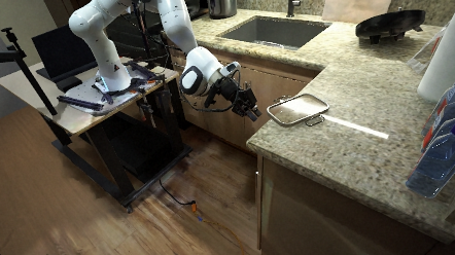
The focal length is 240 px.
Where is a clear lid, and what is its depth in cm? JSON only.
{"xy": [290, 118], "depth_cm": 77.6}
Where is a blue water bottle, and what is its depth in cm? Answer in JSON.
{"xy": [428, 168], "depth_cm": 49.4}
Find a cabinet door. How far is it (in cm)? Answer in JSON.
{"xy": [259, 196], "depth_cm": 93.1}
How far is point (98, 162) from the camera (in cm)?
205.6
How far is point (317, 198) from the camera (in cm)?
72.5
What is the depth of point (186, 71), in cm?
92.0
